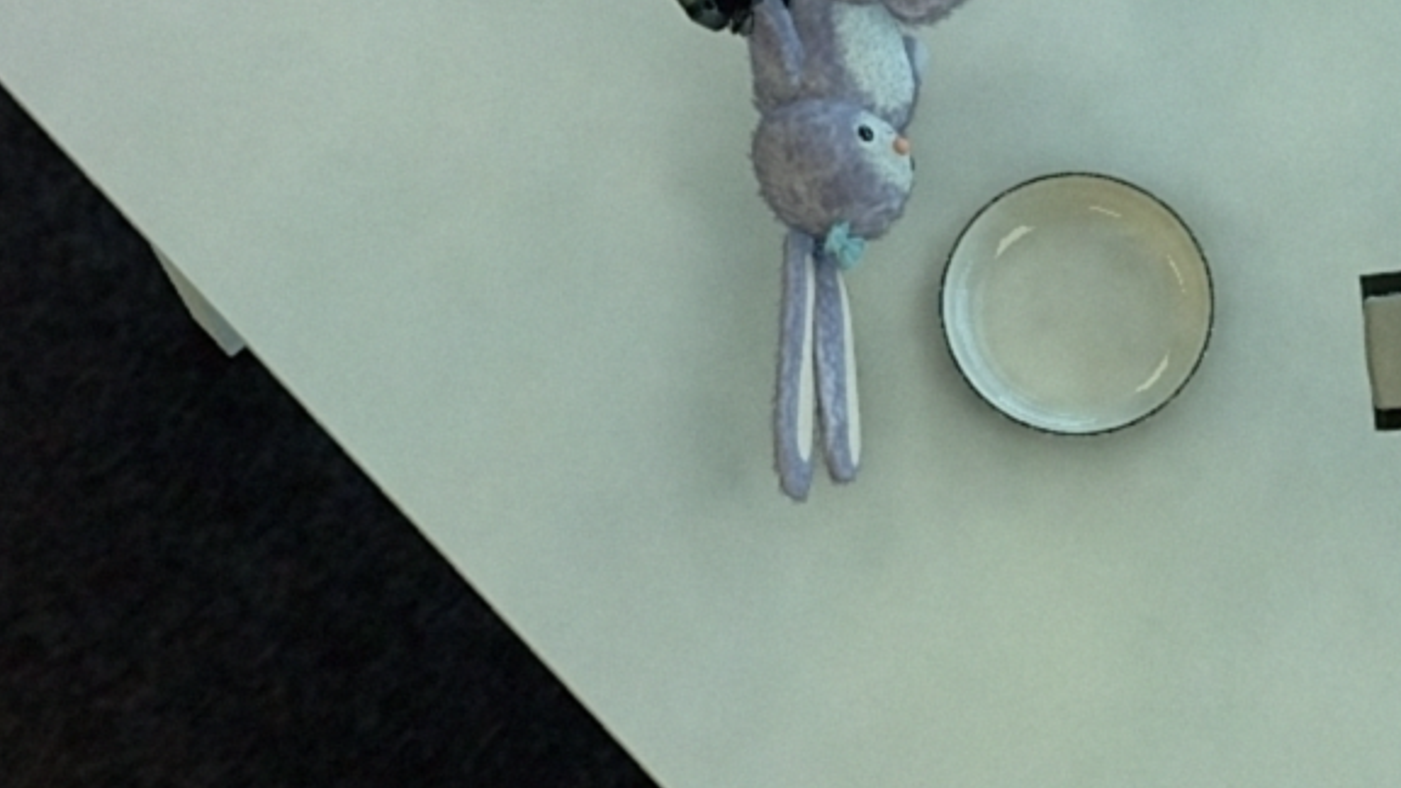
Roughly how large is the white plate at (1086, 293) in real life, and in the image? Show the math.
Real size ≈ 17.8 cm
Edge pixels: (982, 398), (1172, 209)
Apparent size = √((1172 - 982)² + (398 - 209)²) = 268 px
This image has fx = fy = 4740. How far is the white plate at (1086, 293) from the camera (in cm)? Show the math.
Depth = focal length × real size / apparent size = 4740 × 17.8 / 268 = 314.8 cm
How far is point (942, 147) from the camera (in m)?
3.169
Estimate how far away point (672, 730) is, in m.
3.061
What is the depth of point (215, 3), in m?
3.199
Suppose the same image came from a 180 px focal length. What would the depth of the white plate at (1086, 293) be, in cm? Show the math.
Depth = focal length × real size / apparent size = 180 × 17.8 / 268 = 12.0 cm
